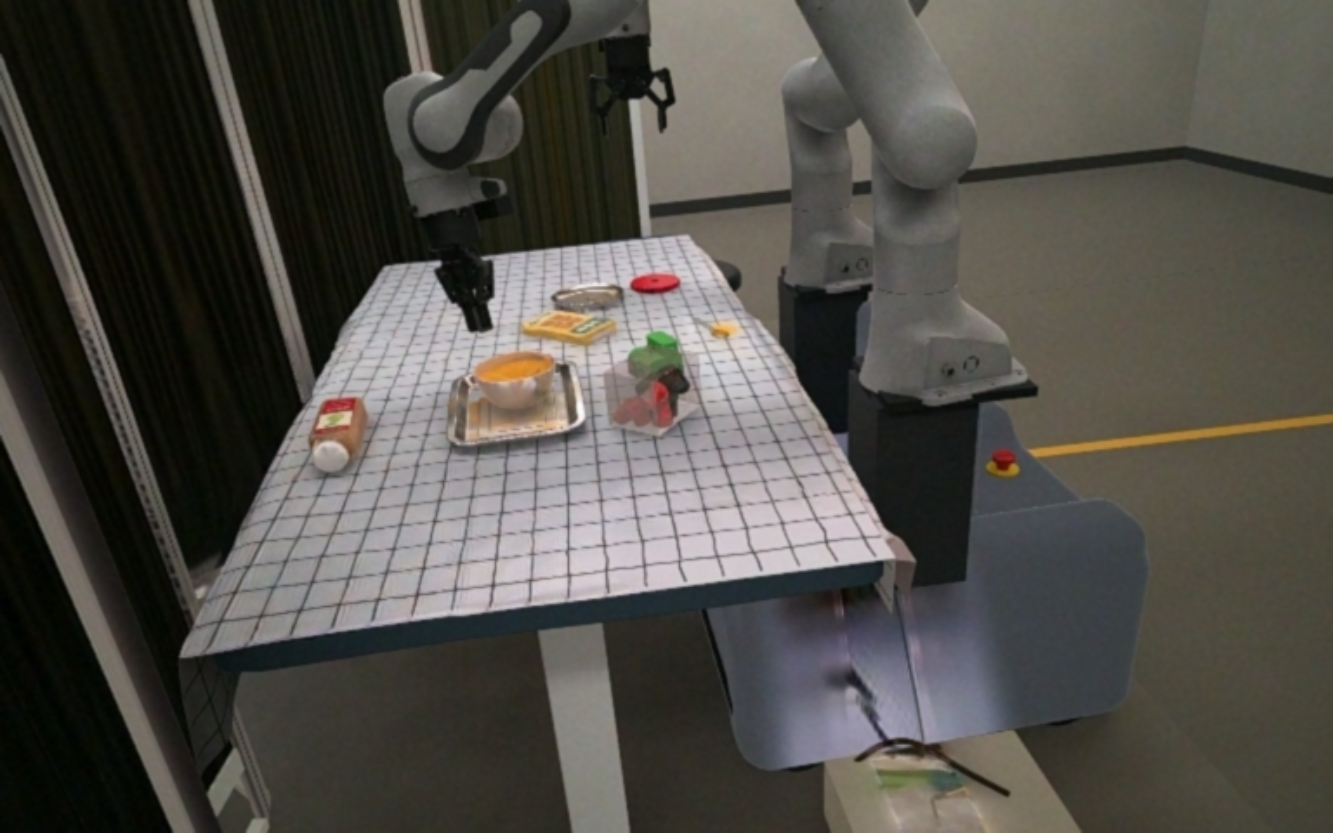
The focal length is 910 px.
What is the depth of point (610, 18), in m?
1.092
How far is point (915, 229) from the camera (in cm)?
114.1
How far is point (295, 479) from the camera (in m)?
1.154
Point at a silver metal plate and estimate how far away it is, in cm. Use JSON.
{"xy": [578, 297], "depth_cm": 175.5}
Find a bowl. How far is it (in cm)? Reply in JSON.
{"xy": [504, 393], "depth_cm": 125.2}
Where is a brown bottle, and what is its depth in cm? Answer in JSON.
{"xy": [335, 420], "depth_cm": 121.5}
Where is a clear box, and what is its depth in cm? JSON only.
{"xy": [655, 375], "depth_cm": 116.9}
